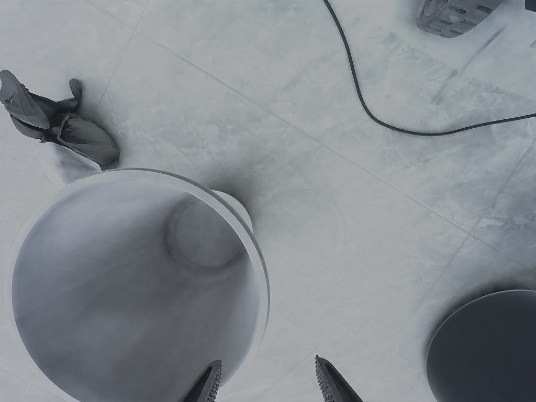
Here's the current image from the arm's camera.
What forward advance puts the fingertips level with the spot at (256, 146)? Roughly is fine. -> ~25 cm.
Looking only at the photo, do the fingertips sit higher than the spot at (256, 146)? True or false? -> False.
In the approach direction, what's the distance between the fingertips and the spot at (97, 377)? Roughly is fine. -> ~8 cm.
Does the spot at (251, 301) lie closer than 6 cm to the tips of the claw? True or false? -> False.
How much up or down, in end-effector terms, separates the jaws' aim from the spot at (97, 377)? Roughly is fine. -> 6 cm down.
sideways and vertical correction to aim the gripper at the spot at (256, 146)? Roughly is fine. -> 2 cm left, 24 cm up.
